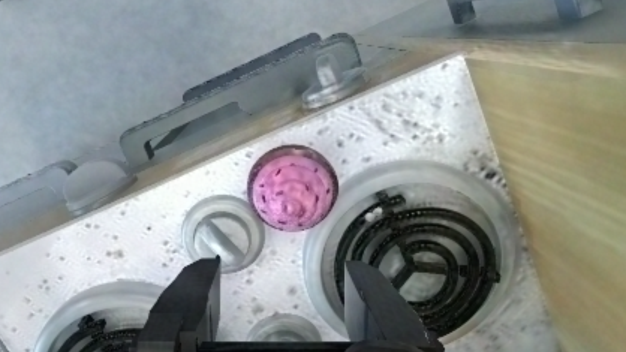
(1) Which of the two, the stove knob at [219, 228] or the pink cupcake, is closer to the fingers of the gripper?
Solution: pink cupcake
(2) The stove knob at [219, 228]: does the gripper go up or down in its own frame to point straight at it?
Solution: down
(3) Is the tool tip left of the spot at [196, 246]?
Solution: no
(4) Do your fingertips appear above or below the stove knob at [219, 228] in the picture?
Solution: below
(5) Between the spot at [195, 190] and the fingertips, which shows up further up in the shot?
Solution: the spot at [195, 190]
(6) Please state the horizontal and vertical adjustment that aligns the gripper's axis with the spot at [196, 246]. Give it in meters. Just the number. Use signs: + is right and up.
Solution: [-0.053, -0.029]
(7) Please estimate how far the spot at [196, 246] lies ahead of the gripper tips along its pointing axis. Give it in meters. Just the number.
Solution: 0.086
